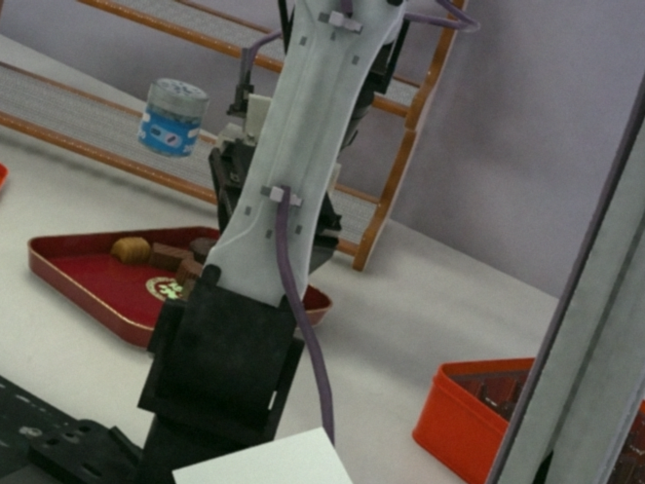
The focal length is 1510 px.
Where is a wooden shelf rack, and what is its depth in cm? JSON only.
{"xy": [48, 106], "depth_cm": 157.6}
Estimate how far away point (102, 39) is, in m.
1.819
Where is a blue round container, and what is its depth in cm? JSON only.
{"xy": [164, 128], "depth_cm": 152.7}
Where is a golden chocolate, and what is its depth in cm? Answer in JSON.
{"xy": [134, 253], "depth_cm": 130.1}
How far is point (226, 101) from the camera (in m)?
1.744
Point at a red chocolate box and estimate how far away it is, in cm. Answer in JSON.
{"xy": [454, 422], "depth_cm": 112.0}
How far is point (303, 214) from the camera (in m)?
0.868
